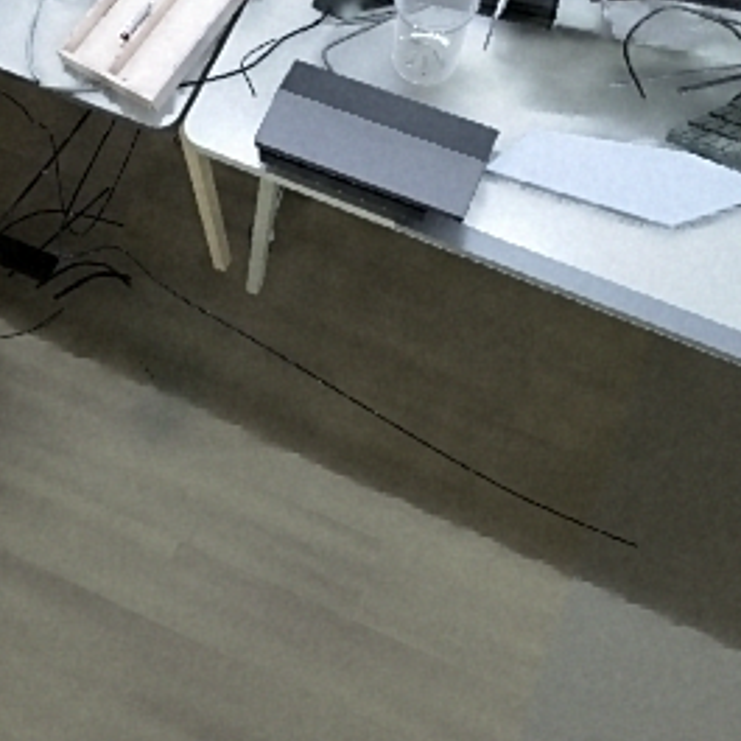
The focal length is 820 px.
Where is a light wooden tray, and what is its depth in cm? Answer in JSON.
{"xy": [197, 12], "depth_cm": 121.9}
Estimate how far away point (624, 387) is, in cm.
177.8
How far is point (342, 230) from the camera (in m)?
1.90
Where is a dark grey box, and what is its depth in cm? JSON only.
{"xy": [406, 155], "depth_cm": 110.1}
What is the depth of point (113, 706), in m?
1.65
